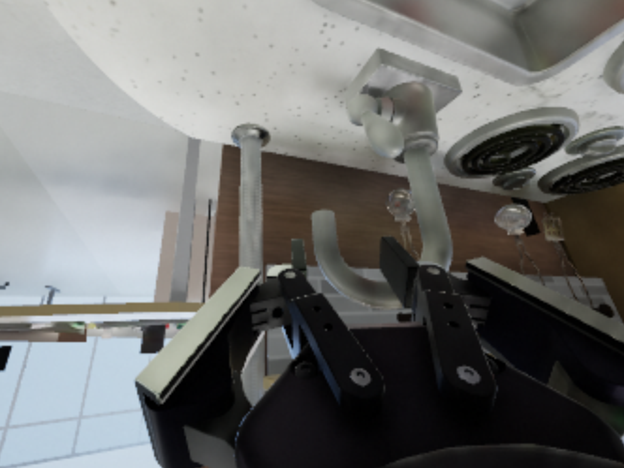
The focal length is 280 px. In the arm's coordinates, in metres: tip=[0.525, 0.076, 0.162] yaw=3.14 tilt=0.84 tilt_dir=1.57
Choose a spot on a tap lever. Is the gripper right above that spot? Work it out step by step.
Tap lever: pixel (382, 138)
Going straight down, the gripper lands at: (317, 58)
Offset right in the picture: about 0.036 m
Offset up in the picture: about 0.008 m (measured in the arm's xy plane; from this camera angle, the point appears below the landing spot)
Picture right, in the arm's axes = (cos(yaw), sin(yaw)) = (cos(3.14), sin(3.14)) = (-1.000, 0.002)
Picture up, in the arm's axes = (-sin(yaw), cos(yaw)) = (-0.002, -1.000)
Move = offset right * picture right + offset up * picture up = 0.036 * (-1.000, 0.002) + 0.008 * (-0.002, -1.000) = (-0.036, -0.008) m
Target = tip + move = (0.525, 0.076) + (-0.036, -0.008) = (0.489, 0.068) m
Length of the move = sqrt((-0.036)^2 + (-0.008)^2) = 0.037 m
Lined up (within 0.02 m)? 0.037 >= 0.02, so no
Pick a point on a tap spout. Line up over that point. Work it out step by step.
Tap spout: pixel (427, 179)
Going straight down, the gripper lands at: (317, 58)
Offset right in the picture: about 0.077 m
Offset up in the picture: about -0.026 m
Picture right, in the arm's axes = (cos(yaw), sin(yaw)) = (cos(3.14), sin(3.14)) = (-1.000, 0.002)
Picture up, in the arm's axes = (-sin(yaw), cos(yaw)) = (-0.002, -1.000)
Move = offset right * picture right + offset up * picture up = 0.077 * (-1.000, 0.002) + (-0.026) * (-0.002, -1.000) = (-0.077, 0.026) m
Target = tip + move = (0.525, 0.076) + (-0.077, 0.026) = (0.448, 0.102) m
Length of the move = sqrt((-0.077)^2 + 0.026^2) = 0.081 m
Lined up to begin with (within 0.02 m)? 0.081 >= 0.02, so no
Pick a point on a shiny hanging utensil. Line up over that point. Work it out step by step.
Shiny hanging utensil: pixel (514, 224)
Going straight down, the gripper lands at: (317, 58)
Offset right in the picture: about 0.277 m
Offset up in the picture: about -0.205 m
Picture right, in the arm's axes = (cos(yaw), sin(yaw)) = (cos(3.14), sin(3.14)) = (-1.000, 0.002)
Picture up, in the arm's axes = (-sin(yaw), cos(yaw)) = (-0.002, -1.000)
Move = offset right * picture right + offset up * picture up = 0.277 * (-1.000, 0.002) + (-0.205) * (-0.002, -1.000) = (-0.277, 0.206) m
Target = tip + move = (0.525, 0.076) + (-0.277, 0.206) = (0.248, 0.282) m
Length of the move = sqrt((-0.277)^2 + 0.206^2) = 0.345 m
Lined up to begin with (within 0.02 m)? 0.345 >= 0.02, so no
